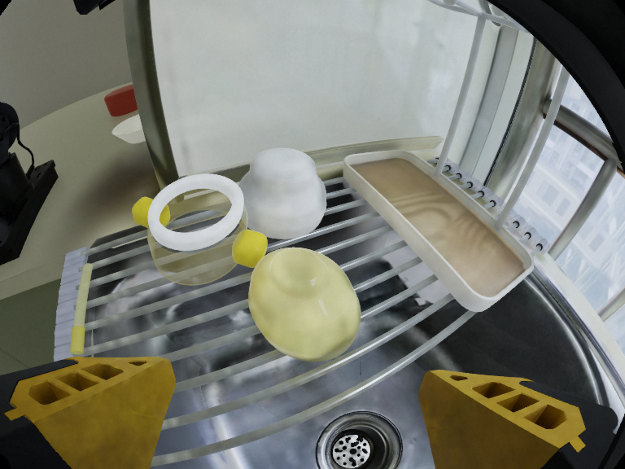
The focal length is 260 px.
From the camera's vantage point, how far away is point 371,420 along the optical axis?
274 millimetres

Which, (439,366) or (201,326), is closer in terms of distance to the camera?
(201,326)

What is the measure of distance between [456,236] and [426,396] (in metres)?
0.158

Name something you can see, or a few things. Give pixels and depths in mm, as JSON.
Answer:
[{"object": "rectangular tray", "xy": [401, 191], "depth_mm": 239}, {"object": "pale yellow tube", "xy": [77, 347], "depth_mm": 112}, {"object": "white-rimmed container", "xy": [222, 258], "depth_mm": 161}, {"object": "sink drain strainer", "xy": [365, 431], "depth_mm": 282}, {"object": "white container", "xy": [273, 183], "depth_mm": 174}]

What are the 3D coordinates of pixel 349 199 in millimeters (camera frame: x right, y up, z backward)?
(37, 35, -260)

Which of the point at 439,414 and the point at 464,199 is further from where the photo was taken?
the point at 464,199

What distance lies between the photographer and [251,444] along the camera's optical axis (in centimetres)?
24.0

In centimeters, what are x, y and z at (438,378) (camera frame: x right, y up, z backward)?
(4.3, -4.9, -7.3)

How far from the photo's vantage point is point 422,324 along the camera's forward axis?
1.048 feet

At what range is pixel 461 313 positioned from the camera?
26.8cm

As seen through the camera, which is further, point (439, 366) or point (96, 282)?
point (439, 366)

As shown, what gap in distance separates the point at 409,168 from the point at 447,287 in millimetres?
150

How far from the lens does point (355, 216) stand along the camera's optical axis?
0.263 metres

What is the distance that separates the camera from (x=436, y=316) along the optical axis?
297 mm

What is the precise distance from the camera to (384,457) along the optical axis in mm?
240

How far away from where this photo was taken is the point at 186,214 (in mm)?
223

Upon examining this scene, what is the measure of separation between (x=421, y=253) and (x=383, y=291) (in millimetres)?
174

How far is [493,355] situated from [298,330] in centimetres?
27.3
